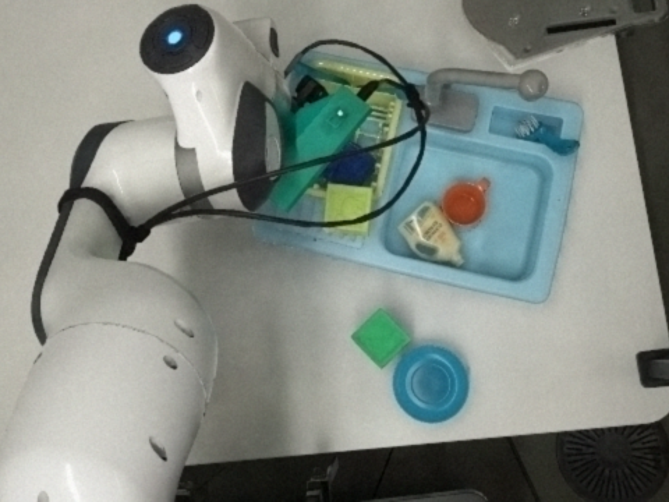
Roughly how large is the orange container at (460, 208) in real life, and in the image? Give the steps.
Real span ≈ 5.9 cm
Edge pixels: (441, 208), (486, 199)
Apparent span = √((486 − 441)² + (208 − 199)²) = 46 px
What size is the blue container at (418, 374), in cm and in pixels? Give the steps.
Real span ≈ 9.9 cm
Edge pixels: (431, 344), (431, 423)
Apparent span = 423 − 344 = 79 px
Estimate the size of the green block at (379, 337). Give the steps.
Real span ≈ 5.5 cm
Edge pixels: (364, 322), (396, 354)
Apparent span = √((396 − 364)² + (354 − 322)²) = 45 px
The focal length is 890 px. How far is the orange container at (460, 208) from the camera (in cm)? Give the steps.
Distance from the camera = focal length × real span ÷ apparent span = 890 × 5.9 ÷ 46 = 114.2 cm
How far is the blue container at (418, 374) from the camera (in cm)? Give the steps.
Distance from the camera = focal length × real span ÷ apparent span = 890 × 9.9 ÷ 79 = 111.5 cm
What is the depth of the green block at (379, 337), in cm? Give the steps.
Distance from the camera = focal length × real span ÷ apparent span = 890 × 5.5 ÷ 45 = 108.8 cm
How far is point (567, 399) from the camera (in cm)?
117.5
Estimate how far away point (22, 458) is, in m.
0.467
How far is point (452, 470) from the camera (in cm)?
179.1
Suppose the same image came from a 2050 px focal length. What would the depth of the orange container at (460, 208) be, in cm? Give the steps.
Distance from the camera = focal length × real span ÷ apparent span = 2050 × 5.9 ÷ 46 = 262.9 cm
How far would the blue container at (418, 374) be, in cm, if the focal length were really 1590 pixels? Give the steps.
Distance from the camera = focal length × real span ÷ apparent span = 1590 × 9.9 ÷ 79 = 199.3 cm
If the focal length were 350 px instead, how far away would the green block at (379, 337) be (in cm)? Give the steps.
Distance from the camera = focal length × real span ÷ apparent span = 350 × 5.5 ÷ 45 = 42.8 cm
